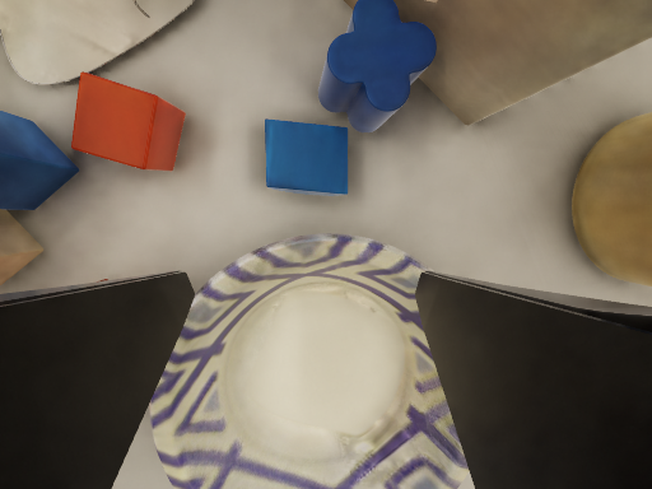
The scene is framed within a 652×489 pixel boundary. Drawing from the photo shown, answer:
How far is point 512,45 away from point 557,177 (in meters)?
0.098

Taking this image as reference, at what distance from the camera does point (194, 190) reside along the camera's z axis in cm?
16.3

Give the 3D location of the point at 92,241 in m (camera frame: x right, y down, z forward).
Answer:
(-0.115, -0.002, 0.162)

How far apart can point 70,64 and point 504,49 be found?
0.600 feet

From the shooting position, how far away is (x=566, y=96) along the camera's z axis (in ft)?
0.575

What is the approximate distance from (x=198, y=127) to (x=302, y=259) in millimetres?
87

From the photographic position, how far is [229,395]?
0.169 metres

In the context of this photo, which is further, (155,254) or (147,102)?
(155,254)

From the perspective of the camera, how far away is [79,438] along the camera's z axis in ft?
0.202

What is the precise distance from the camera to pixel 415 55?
0.414 feet

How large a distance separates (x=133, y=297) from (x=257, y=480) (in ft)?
0.439

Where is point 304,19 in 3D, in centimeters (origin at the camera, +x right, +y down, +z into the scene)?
(-1.0, -10.9, 15.9)

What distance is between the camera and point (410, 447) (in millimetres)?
167

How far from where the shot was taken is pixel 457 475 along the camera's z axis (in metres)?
0.150

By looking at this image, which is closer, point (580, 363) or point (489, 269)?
point (580, 363)

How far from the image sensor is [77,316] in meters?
0.060

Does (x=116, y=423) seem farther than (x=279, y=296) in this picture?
No
